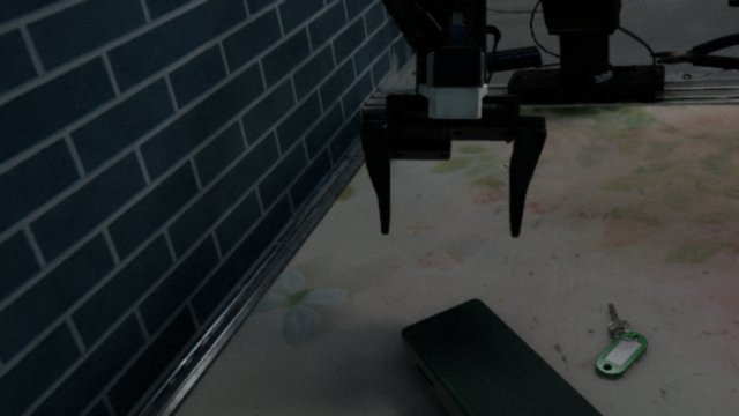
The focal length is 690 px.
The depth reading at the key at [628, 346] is 20.1 in.
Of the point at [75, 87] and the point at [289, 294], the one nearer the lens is the point at [75, 87].
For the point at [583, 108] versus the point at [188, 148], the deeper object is the point at [583, 108].
